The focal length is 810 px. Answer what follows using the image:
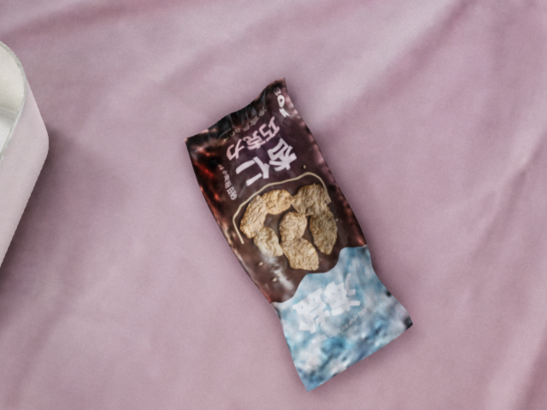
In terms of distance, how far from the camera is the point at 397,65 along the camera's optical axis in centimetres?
62.4

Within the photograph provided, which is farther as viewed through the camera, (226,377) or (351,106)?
(351,106)

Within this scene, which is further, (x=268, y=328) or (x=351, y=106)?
(x=351, y=106)

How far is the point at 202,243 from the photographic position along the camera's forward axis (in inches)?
23.20

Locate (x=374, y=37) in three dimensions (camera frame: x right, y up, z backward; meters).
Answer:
(0.079, 0.131, -0.633)

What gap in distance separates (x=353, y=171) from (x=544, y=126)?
151mm

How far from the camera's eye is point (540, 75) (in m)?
0.630

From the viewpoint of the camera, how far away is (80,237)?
1.925ft

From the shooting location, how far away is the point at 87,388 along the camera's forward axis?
0.562 metres

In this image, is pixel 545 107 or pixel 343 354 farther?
pixel 545 107

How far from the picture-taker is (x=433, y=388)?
22.50 inches

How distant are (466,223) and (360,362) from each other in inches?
5.11

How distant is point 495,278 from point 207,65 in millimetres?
267

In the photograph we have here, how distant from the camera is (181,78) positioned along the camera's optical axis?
618mm

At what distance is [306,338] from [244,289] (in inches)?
2.33

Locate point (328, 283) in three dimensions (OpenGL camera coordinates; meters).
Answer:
(0.038, -0.054, -0.557)

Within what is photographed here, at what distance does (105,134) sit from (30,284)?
0.123 meters

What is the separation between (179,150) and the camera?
605 mm

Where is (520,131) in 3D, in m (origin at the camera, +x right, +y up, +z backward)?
(0.188, 0.056, -0.619)

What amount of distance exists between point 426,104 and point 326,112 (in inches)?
3.07

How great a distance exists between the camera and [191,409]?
1.842 ft
